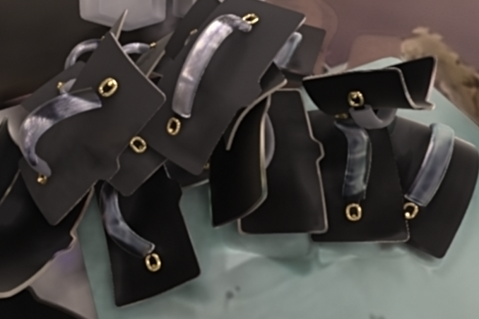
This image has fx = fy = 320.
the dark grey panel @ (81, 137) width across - 10.9 cm
